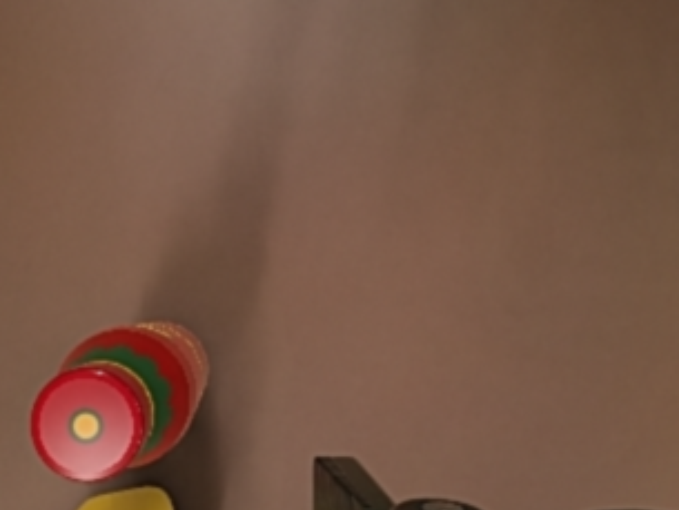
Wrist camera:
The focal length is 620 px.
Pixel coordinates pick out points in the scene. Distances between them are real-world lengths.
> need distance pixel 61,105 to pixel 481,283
11.0 in
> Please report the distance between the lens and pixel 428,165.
15.8 in
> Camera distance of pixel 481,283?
15.7 in
